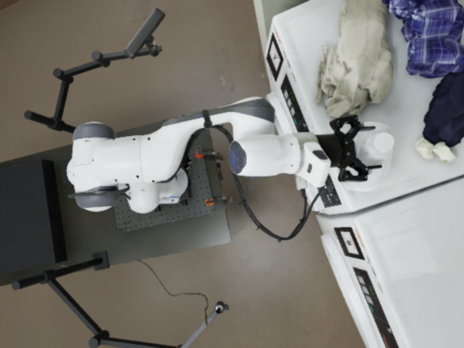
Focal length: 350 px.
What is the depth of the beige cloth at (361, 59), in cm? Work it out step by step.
True span ≈ 20.3 cm
Opposite edges: (320, 59), (392, 59)
Span in pixels = 392 − 320 = 72 px
Depth = focal length × true span / span in pixels = 350 × 20.3 / 72 = 98.7 cm
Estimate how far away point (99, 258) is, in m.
1.58
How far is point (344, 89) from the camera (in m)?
1.03
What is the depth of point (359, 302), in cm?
132.8
